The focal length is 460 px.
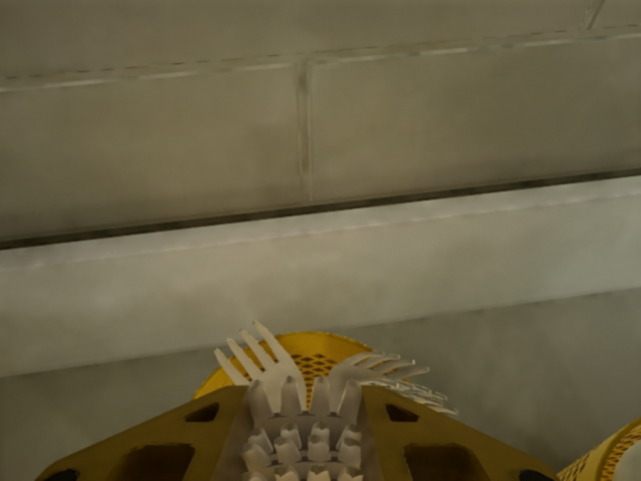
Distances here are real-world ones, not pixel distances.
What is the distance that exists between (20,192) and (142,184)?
0.049 meters

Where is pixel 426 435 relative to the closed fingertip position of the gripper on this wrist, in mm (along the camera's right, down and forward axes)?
(21, -2, -22)

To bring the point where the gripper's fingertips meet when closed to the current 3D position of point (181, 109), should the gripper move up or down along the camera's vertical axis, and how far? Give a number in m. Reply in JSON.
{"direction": "up", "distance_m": 0.083}

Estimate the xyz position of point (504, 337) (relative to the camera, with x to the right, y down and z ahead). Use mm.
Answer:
(119, 63, 298)

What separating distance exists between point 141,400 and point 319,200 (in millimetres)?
164

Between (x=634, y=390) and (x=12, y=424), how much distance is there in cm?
36.8

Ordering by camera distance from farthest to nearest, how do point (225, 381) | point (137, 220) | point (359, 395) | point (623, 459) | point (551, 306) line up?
point (551, 306), point (137, 220), point (225, 381), point (623, 459), point (359, 395)

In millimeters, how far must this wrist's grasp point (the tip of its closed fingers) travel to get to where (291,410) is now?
4

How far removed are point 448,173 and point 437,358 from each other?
127 mm

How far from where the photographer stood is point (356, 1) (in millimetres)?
148

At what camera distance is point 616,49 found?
179 millimetres

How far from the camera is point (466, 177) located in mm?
225

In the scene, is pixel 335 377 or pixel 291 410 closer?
pixel 291 410

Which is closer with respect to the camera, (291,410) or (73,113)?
(291,410)

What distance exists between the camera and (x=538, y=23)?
0.164 metres

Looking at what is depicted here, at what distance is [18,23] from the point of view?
0.138 meters

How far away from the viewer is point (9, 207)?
7.69 inches

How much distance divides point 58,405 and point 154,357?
0.059 metres

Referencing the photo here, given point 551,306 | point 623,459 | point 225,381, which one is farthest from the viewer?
point 551,306

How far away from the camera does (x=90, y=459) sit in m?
0.070

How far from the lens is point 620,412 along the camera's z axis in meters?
0.269

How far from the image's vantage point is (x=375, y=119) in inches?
7.39

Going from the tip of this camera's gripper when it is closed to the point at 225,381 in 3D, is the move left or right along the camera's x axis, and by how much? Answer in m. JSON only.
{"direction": "left", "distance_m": 0.035}

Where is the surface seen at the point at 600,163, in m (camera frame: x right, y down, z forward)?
(0.142, -0.039, 0.232)

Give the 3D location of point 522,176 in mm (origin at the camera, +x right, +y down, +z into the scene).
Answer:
(102, -32, 233)

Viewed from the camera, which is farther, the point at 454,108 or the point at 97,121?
the point at 454,108

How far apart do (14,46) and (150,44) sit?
41 mm
